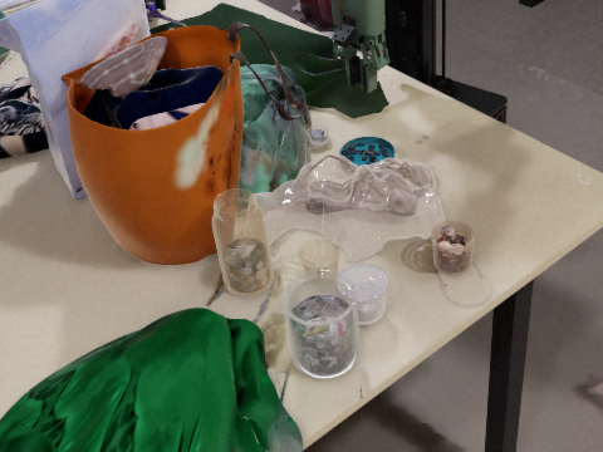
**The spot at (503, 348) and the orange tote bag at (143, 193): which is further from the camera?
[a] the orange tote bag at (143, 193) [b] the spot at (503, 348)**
[b]

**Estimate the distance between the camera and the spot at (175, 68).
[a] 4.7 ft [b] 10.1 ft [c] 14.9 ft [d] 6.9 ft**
[a]

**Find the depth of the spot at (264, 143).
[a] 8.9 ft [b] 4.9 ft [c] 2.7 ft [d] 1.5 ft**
[b]

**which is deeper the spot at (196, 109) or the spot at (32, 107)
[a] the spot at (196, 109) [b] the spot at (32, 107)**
[b]

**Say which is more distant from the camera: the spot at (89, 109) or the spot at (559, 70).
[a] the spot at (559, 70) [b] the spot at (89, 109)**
[a]

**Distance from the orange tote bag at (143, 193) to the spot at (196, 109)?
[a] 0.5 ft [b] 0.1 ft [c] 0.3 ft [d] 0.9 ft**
[a]

